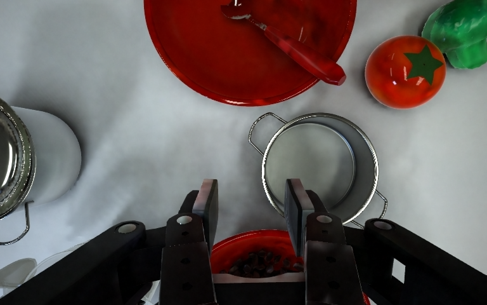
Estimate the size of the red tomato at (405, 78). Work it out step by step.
True size ~ 6.1 cm
Opposite edges: (405, 35), (405, 109)
Apparent size = 109 - 35 = 74 px
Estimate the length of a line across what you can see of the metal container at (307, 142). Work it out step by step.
True size ~ 9.6 cm
Opposite edges: (261, 170), (378, 170)
Apparent size = 378 - 261 = 117 px
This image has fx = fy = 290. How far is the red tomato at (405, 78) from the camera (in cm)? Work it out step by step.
Depth = focal length * true size / apparent size = 290 * 6.1 / 74 = 23.9 cm
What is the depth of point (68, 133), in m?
0.267
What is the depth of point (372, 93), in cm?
26.4
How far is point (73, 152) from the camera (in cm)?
26.5
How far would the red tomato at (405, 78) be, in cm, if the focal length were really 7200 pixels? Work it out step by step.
Depth = focal length * true size / apparent size = 7200 * 6.1 / 74 = 593.5 cm
